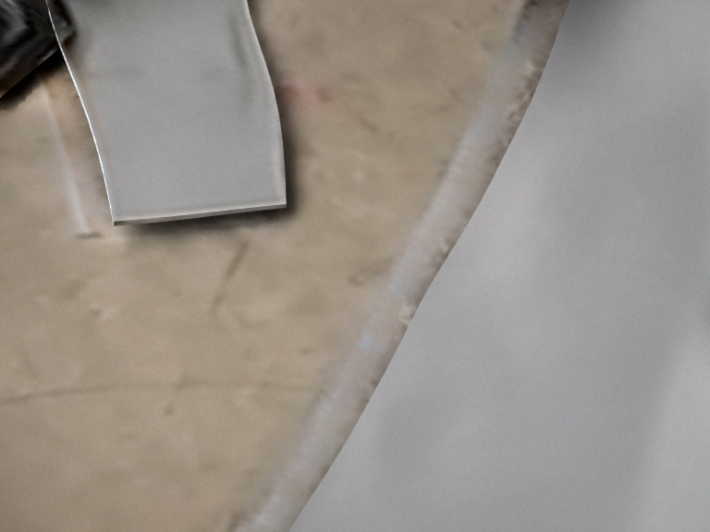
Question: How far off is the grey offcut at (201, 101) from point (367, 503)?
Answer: 25.0 cm

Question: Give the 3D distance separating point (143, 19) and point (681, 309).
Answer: 34.3 cm

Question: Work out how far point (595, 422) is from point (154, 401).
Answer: 21.9 cm

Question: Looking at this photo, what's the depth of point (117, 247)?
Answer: 121.6 cm

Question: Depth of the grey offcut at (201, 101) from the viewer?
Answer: 124.8 cm

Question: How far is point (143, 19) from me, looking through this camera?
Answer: 127.7 cm

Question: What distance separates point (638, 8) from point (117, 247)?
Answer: 31.9 cm

